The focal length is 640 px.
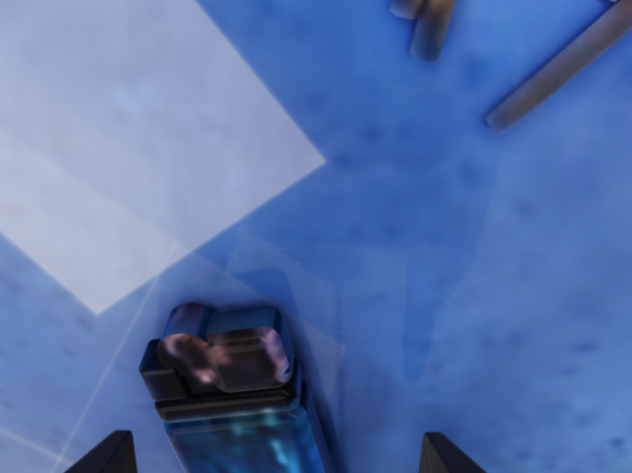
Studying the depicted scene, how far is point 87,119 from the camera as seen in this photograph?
94 millimetres

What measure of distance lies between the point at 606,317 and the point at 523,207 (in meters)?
0.027

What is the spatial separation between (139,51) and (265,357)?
51mm

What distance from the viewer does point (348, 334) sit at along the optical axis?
11.4cm

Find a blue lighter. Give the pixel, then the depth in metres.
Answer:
(217, 420), 0.113 metres

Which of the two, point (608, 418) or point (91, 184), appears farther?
point (608, 418)

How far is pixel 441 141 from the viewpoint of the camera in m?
0.094

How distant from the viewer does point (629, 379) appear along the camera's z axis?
0.117m

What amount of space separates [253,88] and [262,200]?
0.71 inches

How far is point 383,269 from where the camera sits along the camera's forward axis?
10.6 cm

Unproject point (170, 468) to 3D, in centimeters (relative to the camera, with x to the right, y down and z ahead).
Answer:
(-3.2, 5.1, 13.7)

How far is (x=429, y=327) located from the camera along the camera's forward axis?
113mm

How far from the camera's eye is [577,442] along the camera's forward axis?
0.416 feet

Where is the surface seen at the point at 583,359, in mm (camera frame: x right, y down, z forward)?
(47, 22, 115)

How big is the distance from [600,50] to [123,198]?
71mm

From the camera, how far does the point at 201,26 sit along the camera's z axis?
0.086 meters

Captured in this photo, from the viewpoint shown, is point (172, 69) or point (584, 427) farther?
point (584, 427)
